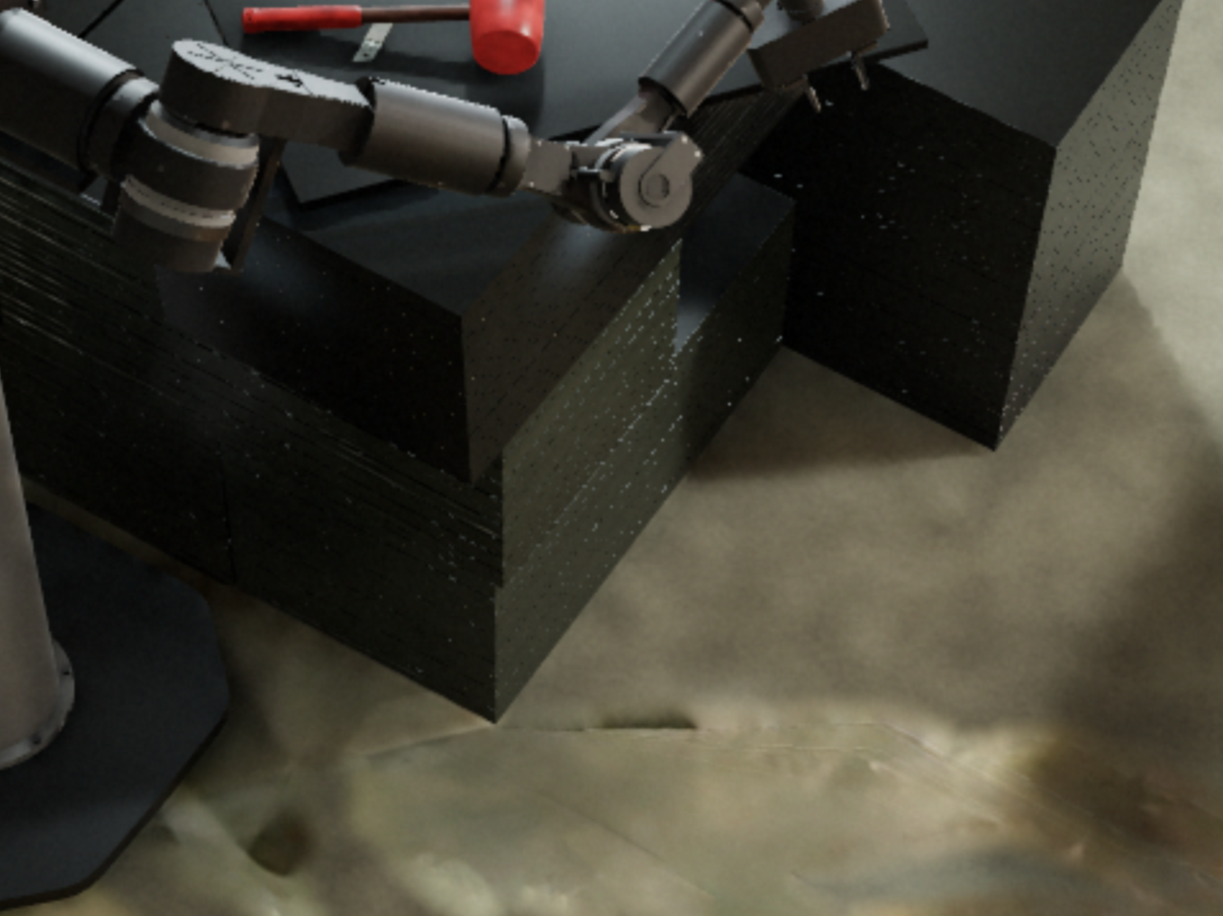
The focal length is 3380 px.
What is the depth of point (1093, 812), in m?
4.146
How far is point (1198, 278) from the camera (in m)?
4.664
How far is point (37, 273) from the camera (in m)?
3.856
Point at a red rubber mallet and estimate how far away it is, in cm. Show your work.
Pixel: (490, 14)
Endpoints: (243, 10), (543, 10)
Span in the image = 543 - 243 = 300 px
Physical span ~ 30.9 cm
Depth = focal length * physical span / span in the image = 3380 * 30.9 / 300 = 348.1 cm
